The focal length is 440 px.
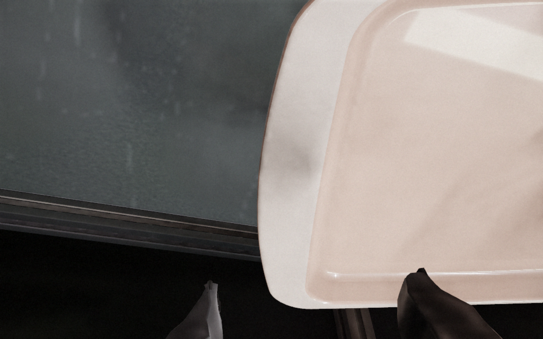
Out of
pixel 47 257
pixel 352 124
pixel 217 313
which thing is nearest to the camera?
pixel 217 313

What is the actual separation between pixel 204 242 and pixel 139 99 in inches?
4.79

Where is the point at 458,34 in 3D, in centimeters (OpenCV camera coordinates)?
(5.1, -3.7, 12.1)

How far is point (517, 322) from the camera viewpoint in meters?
0.399

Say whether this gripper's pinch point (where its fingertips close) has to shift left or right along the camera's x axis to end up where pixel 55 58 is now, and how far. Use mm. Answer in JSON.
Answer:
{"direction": "left", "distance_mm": 127}

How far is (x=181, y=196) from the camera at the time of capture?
1.058 feet

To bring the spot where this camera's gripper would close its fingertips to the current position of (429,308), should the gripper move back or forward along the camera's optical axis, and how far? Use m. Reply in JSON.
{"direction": "back", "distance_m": 0.020}

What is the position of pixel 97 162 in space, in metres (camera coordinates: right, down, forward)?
(-0.115, -0.004, 0.294)

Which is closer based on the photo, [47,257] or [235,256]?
[47,257]

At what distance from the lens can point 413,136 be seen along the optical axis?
0.145 meters

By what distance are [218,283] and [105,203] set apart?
0.102 meters

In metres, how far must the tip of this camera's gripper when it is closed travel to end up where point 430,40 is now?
0.075

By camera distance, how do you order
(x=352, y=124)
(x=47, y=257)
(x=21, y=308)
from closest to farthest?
(x=352, y=124)
(x=21, y=308)
(x=47, y=257)

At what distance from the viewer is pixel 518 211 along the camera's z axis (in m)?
0.176

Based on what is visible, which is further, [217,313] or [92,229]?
[92,229]

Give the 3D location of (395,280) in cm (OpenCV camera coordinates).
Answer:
(5.7, 5.1, 20.2)

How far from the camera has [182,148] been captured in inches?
11.45

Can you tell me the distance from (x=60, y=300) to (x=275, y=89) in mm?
244

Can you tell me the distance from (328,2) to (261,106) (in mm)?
172

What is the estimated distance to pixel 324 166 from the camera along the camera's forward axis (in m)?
0.137

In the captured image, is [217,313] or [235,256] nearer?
[217,313]

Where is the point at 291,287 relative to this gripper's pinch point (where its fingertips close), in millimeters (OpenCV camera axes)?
(-2, 17, 62)

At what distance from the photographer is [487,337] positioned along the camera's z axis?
3.55 inches

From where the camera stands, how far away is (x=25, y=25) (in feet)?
0.743

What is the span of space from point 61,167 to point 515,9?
0.899 ft

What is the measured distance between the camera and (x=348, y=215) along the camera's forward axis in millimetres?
171

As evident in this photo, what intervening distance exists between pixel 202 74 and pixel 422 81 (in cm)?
15.2
